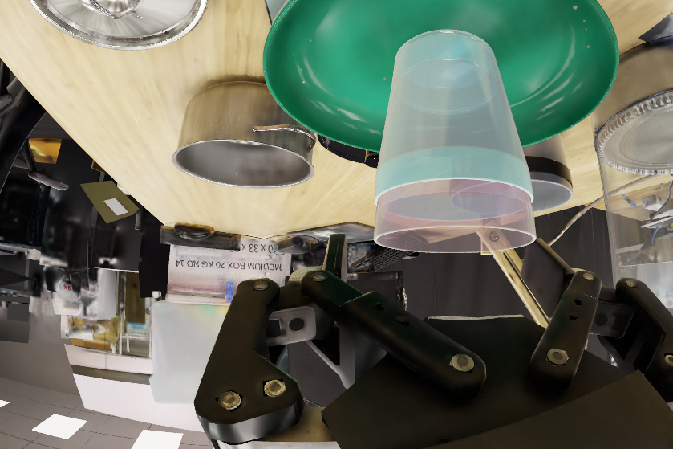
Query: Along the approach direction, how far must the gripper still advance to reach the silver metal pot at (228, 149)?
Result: Around 17.5 centimetres to go.
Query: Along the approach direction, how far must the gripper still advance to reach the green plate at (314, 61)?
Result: Around 4.8 centimetres to go.
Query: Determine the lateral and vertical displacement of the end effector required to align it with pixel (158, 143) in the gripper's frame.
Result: It's 26.9 centimetres left and 3.0 centimetres up.
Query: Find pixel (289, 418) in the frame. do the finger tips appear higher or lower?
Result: In the frame, the finger tips appear higher than pixel (289, 418).
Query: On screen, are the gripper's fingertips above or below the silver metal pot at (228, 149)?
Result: In the image, the gripper's fingertips are below the silver metal pot at (228, 149).
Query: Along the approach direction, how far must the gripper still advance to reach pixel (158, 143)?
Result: Around 19.7 centimetres to go.
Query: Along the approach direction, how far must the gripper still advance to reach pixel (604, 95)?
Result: Around 1.2 centimetres to go.
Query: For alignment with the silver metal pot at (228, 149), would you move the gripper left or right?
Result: Looks like left.
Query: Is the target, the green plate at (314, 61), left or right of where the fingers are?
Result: Left, no doubt.
